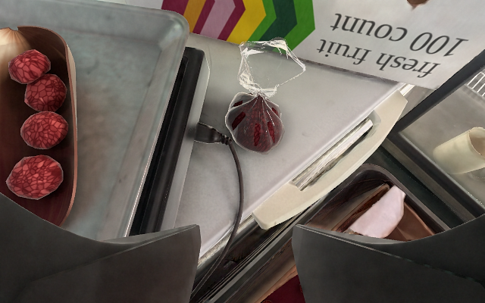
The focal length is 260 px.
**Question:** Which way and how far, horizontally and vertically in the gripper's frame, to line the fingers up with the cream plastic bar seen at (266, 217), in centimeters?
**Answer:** The gripper should go 3 centimeters right and 13 centimeters down.

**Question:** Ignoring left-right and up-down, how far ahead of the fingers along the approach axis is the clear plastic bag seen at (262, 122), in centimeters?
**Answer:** 18 centimeters.

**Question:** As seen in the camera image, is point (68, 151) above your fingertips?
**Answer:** Yes.

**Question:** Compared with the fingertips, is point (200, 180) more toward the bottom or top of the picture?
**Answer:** Point (200, 180) is nearer the top of the picture than the fingertips.

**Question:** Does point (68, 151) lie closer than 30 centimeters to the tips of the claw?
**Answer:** Yes.

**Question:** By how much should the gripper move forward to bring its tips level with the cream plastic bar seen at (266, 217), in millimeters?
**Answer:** 148 millimeters.

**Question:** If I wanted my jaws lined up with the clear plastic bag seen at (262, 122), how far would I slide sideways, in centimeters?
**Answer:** 2 centimeters right.

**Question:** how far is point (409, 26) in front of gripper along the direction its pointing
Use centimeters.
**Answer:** 25 centimeters.

